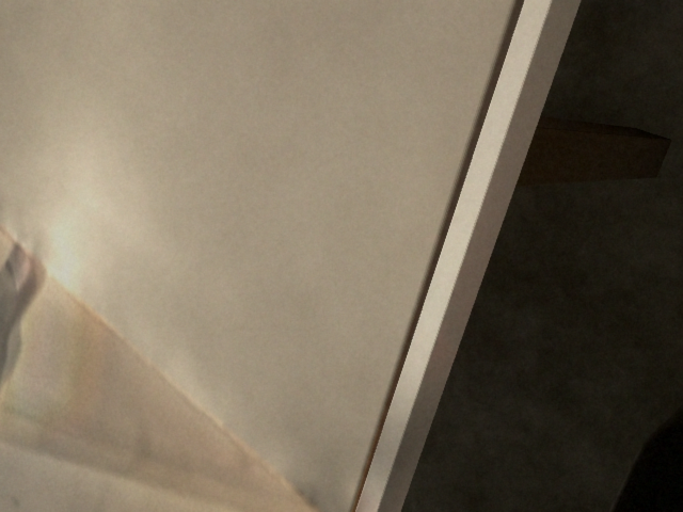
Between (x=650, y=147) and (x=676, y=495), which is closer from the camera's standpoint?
(x=676, y=495)

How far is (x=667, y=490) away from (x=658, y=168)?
0.408 m

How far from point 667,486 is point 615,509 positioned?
0.203ft

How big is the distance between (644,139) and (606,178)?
92 millimetres

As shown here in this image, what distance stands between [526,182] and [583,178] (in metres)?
0.137

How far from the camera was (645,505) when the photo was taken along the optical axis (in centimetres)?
73.6

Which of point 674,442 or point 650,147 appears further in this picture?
point 650,147

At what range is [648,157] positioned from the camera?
88.7 cm

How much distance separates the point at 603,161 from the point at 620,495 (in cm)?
33.1

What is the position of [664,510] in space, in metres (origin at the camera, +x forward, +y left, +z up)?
(0.726, -0.306, -0.241)

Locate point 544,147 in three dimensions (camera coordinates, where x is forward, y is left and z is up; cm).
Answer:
(62.2, -16.5, 8.8)

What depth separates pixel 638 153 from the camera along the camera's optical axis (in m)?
0.848

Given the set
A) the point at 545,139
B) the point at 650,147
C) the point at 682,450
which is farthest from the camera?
the point at 650,147

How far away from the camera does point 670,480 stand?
0.719 m

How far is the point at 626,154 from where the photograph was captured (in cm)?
81.4

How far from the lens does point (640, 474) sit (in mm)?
738

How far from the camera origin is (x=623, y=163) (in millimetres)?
819

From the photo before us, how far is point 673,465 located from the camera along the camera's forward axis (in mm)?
716

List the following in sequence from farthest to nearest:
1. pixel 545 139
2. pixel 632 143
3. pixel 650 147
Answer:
pixel 650 147
pixel 632 143
pixel 545 139

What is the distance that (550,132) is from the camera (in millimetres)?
618

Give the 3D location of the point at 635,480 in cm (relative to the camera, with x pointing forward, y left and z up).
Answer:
(74.3, -28.5, -21.8)

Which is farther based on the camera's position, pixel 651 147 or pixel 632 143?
pixel 651 147
